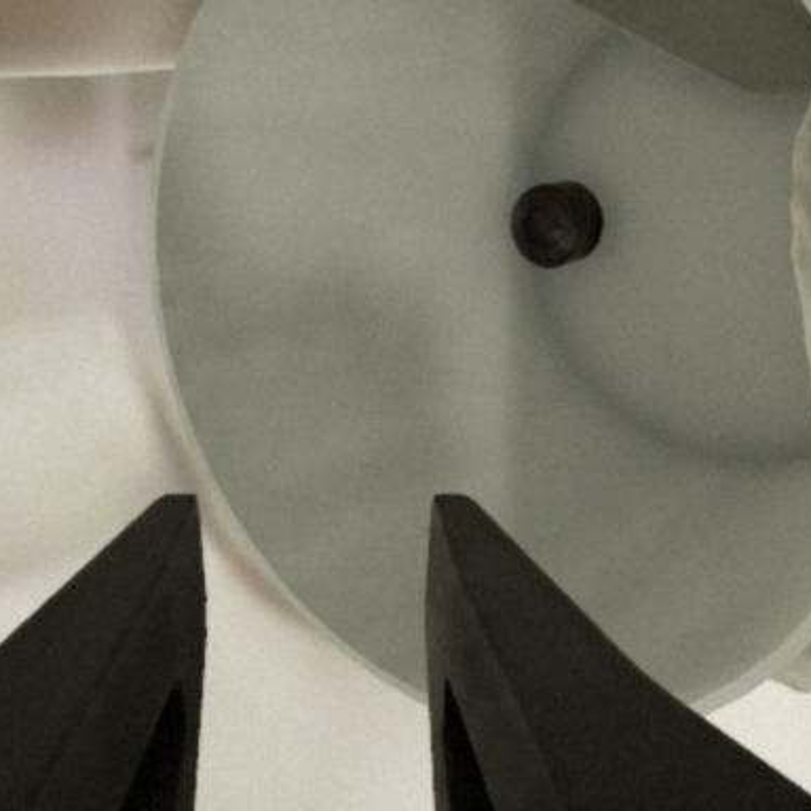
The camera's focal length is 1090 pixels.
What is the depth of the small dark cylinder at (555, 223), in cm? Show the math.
Actual span ~ 1.8 cm
Opposite edges: (511, 235), (601, 212)
Span in pixels = sqrt((601 - 511)**2 + (235 - 212)**2) = 93 px
Depth = focal length * actual span / span in pixels = 1090 * 1.8 / 93 = 21.1 cm
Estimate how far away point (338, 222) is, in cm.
19.5
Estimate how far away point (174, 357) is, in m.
0.175
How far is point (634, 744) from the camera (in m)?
0.049
